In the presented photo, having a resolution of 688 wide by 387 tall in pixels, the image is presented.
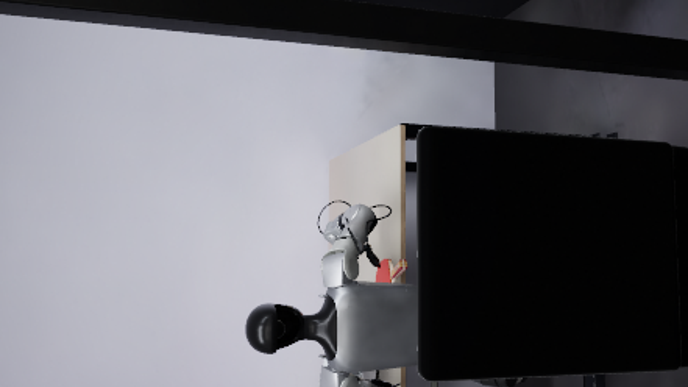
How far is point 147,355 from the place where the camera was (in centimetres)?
241.6

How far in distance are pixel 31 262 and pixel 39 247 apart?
2.43 inches

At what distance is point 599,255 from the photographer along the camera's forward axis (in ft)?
3.927

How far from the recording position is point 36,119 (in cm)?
238.6

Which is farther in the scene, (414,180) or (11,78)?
(414,180)

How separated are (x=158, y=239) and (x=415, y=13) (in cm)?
195.9

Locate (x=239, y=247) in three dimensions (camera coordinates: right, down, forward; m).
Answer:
(-0.413, 0.213, 2.553)

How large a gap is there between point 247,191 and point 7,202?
0.877 m

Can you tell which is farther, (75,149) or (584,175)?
(75,149)

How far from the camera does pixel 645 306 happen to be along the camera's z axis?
121.4cm

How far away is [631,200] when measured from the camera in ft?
4.029

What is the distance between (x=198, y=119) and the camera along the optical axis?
2.557 meters

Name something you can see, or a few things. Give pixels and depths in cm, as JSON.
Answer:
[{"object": "black seat", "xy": [620, 278], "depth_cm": 120.5}]

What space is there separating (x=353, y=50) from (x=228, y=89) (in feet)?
1.852

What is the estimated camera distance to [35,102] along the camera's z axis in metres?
2.391

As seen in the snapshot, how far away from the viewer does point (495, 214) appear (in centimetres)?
114.4

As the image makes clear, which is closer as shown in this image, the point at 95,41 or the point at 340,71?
the point at 95,41

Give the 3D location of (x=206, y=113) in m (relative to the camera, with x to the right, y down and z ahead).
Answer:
(-0.545, -0.319, 2.568)
